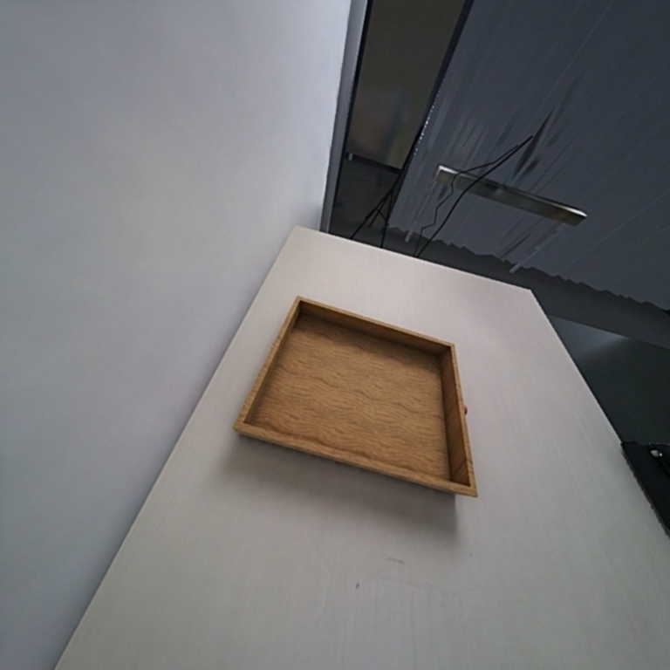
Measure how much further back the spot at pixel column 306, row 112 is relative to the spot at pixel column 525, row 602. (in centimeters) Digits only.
19.2
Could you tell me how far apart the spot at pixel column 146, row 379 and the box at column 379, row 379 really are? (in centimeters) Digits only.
28.1
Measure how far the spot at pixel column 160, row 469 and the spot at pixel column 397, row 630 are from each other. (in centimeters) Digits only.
28.4
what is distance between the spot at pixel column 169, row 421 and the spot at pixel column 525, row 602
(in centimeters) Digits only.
43.3
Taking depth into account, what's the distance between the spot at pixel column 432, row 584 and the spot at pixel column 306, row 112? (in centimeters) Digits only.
76.4
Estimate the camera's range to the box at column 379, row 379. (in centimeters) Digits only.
32.5
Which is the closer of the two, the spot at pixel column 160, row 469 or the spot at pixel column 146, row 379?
spot at pixel column 146, row 379
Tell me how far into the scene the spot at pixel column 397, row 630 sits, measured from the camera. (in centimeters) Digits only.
19.0
